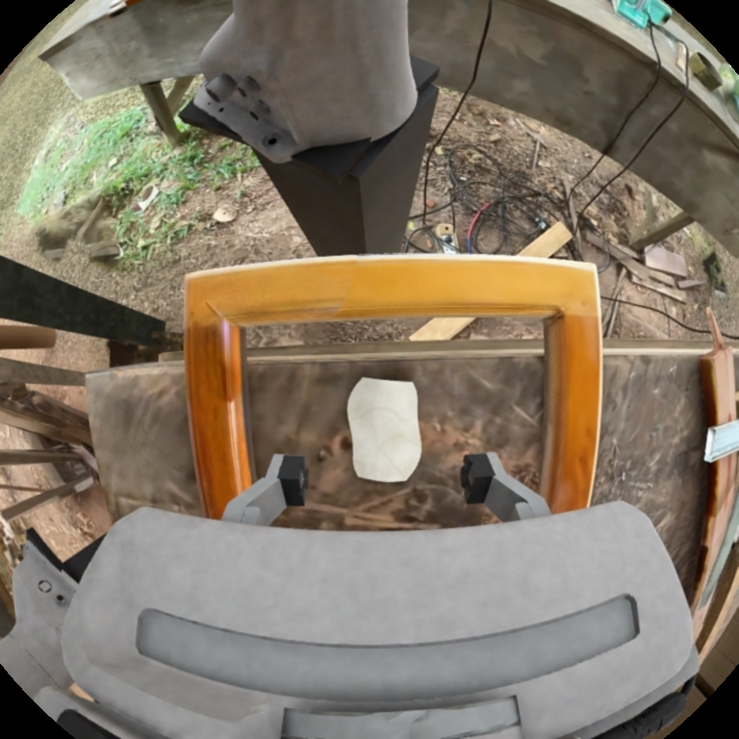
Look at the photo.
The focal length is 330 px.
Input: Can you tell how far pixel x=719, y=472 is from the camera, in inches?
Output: Around 8.2 inches.
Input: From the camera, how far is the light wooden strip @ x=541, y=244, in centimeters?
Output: Roughly 97.4 centimeters from the viewpoint.
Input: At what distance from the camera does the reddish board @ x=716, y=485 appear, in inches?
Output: Roughly 8.3 inches.
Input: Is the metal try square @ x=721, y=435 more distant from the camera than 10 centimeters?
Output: Yes
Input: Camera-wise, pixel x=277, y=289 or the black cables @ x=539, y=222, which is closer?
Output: Pretty sure it's pixel x=277, y=289.
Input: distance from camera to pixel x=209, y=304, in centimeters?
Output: Pixel x=209, y=304 sits about 20.9 centimeters away.
